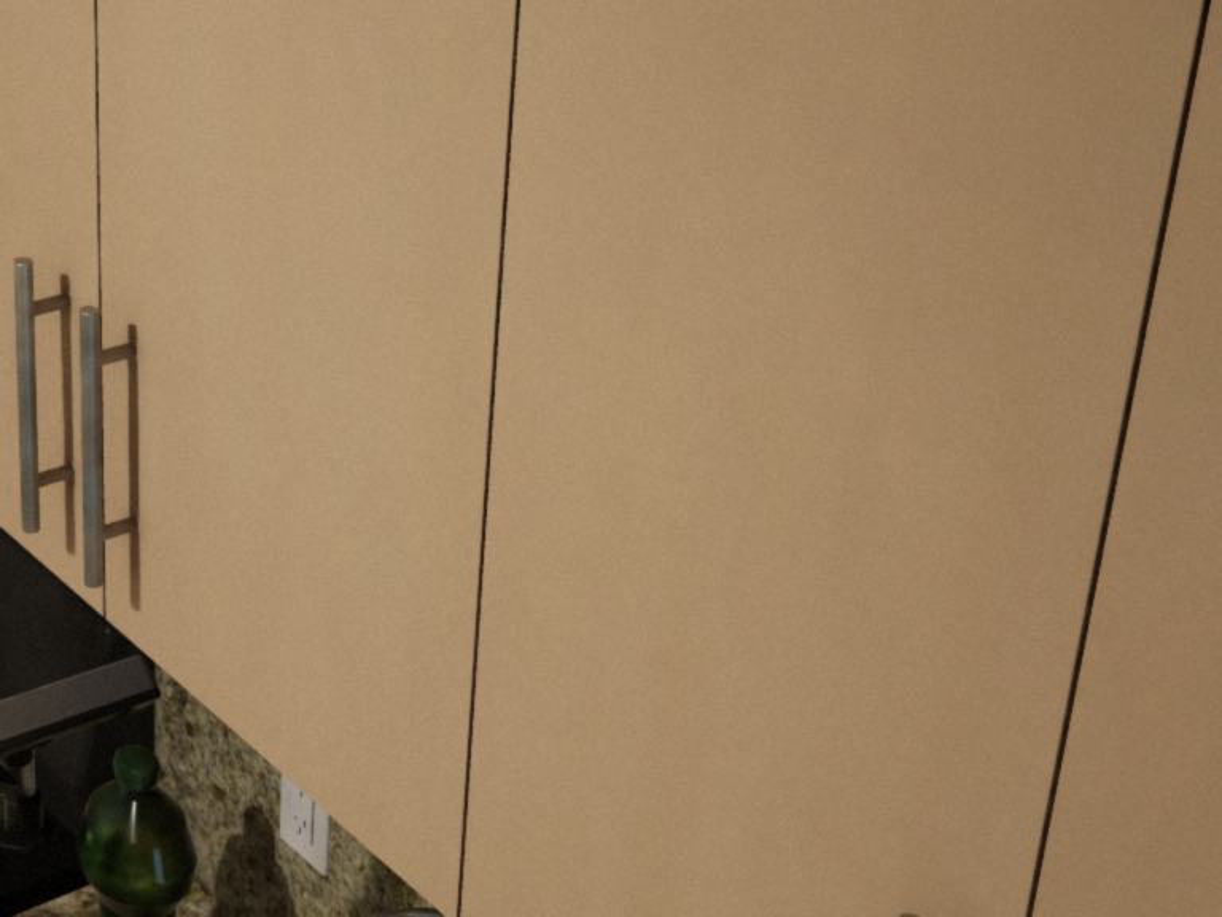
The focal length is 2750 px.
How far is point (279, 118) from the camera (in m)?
1.51
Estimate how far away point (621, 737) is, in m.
1.42
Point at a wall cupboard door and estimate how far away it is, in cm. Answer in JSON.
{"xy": [247, 300], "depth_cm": 159.1}
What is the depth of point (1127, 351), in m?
1.08
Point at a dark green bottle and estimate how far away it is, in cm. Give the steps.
Pixel: (145, 831)
Opposite edges: (76, 847), (196, 847)
Size in pixels = 196 - 76 = 120 px
True size ≈ 10.0 cm
Distance = focal length · true size / size in pixels = 2750 · 10.0 / 120 = 229.2 cm
